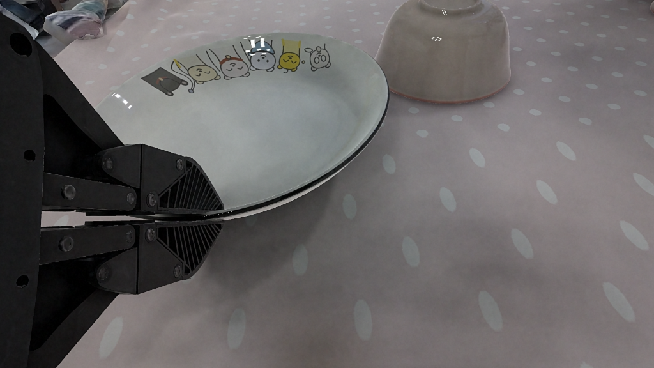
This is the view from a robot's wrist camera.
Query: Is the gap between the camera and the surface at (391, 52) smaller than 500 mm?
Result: Yes.
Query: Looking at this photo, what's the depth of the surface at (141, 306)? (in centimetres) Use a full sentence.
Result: The surface at (141, 306) sits 18.9 cm from the camera.
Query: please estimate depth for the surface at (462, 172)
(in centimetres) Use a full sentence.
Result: In this image, the depth of the surface at (462, 172) is roughly 24.4 cm.
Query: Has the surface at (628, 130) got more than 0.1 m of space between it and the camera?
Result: Yes.
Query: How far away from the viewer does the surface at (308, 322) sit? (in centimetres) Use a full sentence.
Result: Along the camera's viewing axis, the surface at (308, 322) is 17.7 cm out.
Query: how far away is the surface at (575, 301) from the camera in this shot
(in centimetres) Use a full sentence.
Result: The range from the camera to the surface at (575, 301) is 17.7 cm.
